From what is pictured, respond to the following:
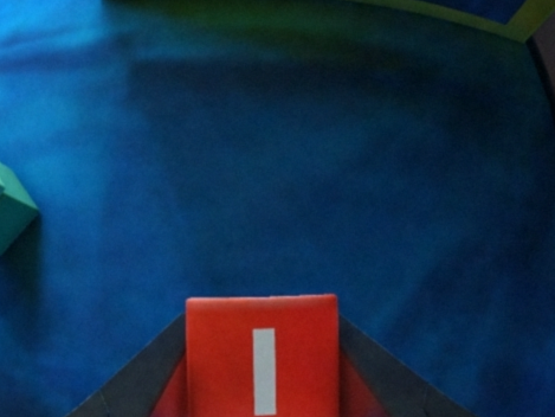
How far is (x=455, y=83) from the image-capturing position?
169mm

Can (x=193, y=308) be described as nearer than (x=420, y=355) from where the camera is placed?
Yes

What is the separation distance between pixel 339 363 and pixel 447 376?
10.1 cm

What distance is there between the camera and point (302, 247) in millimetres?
143

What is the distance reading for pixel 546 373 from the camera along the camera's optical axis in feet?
0.454

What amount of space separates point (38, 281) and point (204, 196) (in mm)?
82

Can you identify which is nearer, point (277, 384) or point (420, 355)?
point (277, 384)

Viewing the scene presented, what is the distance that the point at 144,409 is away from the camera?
4.6 centimetres

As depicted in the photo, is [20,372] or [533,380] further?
[533,380]

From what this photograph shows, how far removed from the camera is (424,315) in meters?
0.140

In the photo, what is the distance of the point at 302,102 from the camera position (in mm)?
158

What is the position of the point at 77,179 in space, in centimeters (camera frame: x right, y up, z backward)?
(-8.7, 1.3, -14.0)

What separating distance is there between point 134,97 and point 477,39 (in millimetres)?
200

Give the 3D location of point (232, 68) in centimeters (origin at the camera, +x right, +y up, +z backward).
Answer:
(-2.0, 6.6, -15.9)

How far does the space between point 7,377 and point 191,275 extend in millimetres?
100

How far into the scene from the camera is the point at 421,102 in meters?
0.165

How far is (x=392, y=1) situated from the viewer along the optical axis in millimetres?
174
